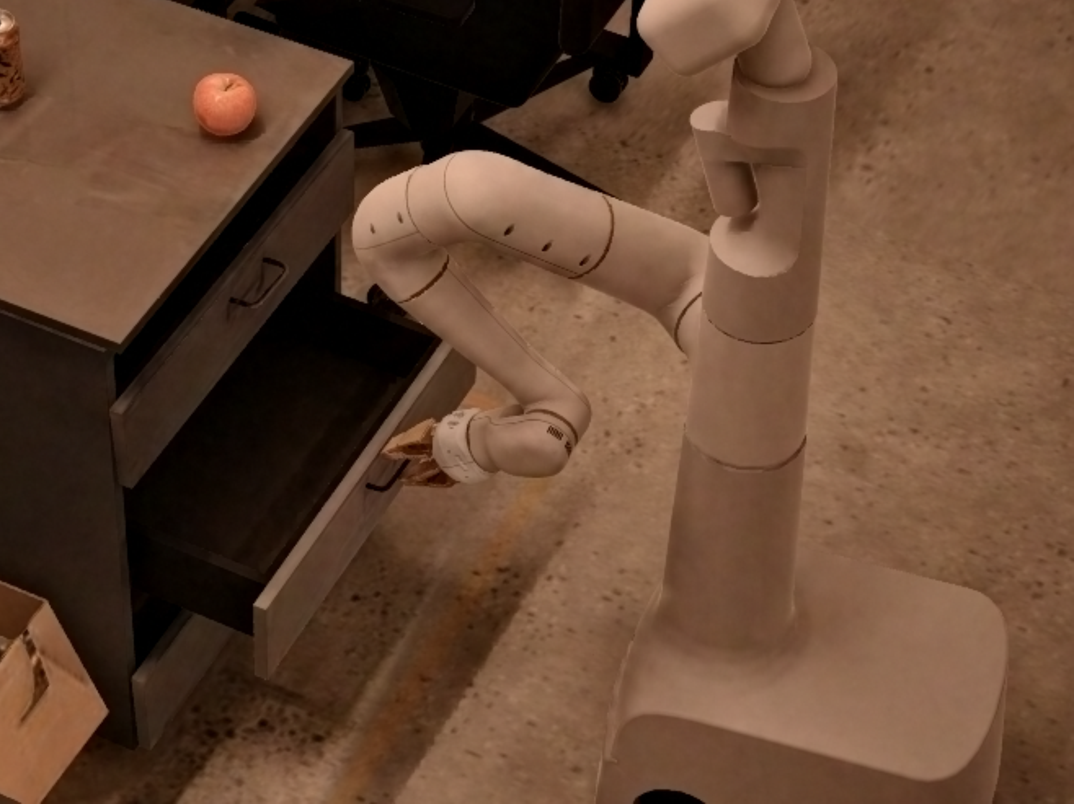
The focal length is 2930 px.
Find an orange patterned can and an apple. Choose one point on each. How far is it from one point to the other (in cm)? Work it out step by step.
Orange patterned can: at (5, 87), depth ≈ 375.8 cm
Apple: at (226, 105), depth ≈ 370.8 cm
Gap across the image ≈ 28.8 cm
Depth gap = 375.8 − 370.8 = 5.0 cm
Distance = √(gap across the image² + depth gap²) = √(28.8² + 5.0²) = 29.2 cm
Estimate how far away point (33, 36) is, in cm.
389.5
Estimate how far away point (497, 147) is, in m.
4.871
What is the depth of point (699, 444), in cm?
365.7
